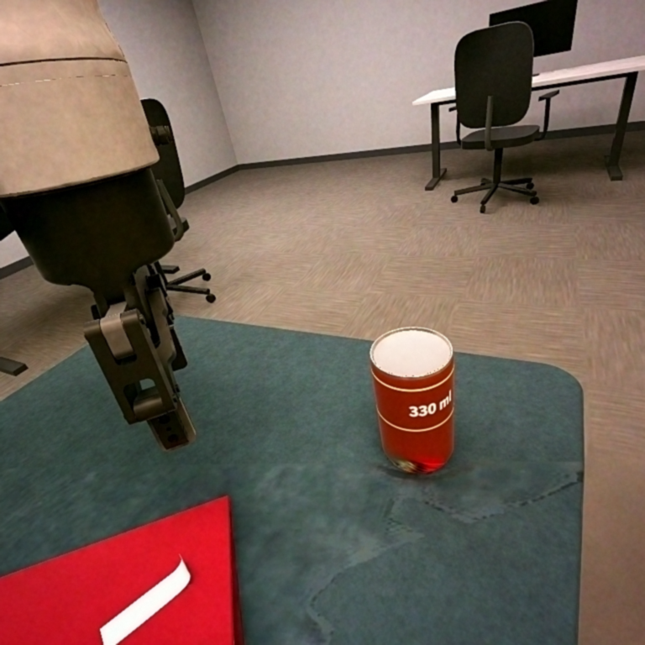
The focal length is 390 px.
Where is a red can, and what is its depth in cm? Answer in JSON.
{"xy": [427, 420], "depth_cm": 30.5}
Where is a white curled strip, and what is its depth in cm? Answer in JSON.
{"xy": [171, 584], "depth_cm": 28.3}
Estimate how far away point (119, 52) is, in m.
0.18
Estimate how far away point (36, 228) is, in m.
0.18
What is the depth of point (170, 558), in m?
0.30
